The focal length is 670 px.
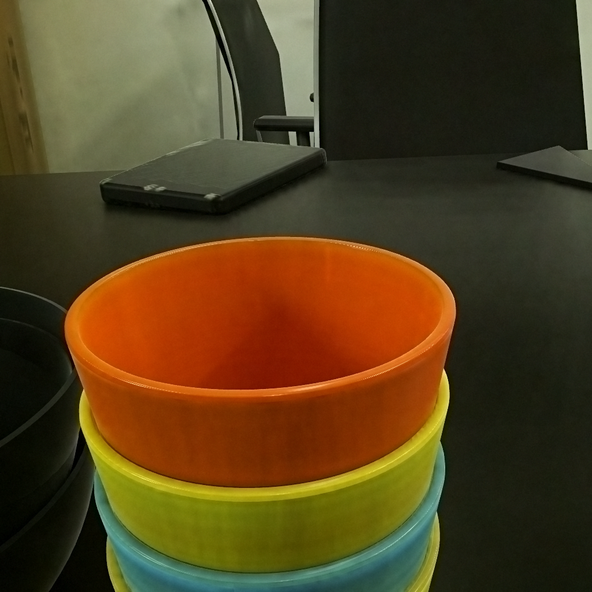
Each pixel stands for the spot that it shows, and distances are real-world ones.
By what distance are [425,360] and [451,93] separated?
1125mm

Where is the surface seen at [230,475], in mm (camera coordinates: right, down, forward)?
(-11, 30, 111)

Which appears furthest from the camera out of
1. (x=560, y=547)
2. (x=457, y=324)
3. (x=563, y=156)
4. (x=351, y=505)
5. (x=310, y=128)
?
(x=310, y=128)

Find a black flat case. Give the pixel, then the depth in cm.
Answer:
(241, 180), 76.6 cm

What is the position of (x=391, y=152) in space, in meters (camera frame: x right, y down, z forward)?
(0.167, -0.252, 1.183)

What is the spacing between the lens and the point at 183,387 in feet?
0.346

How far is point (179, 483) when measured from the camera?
4.47 inches

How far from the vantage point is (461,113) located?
3.801 ft

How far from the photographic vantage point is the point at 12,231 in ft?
2.224

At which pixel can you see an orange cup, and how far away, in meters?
(247,361), 0.180 meters

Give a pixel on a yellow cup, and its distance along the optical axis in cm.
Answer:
[206, 524], 11.5 cm

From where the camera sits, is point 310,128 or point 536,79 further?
point 310,128

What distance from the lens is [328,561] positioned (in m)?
0.122

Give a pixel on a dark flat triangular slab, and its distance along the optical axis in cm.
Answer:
(544, 159), 87.1 cm

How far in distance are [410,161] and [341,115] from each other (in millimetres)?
293

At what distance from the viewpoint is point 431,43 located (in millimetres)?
1139

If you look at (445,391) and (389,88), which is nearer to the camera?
(445,391)

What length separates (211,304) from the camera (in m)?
0.173

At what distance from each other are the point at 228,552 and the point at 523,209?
0.639 metres

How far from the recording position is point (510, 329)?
0.437m

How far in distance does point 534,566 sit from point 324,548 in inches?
6.57
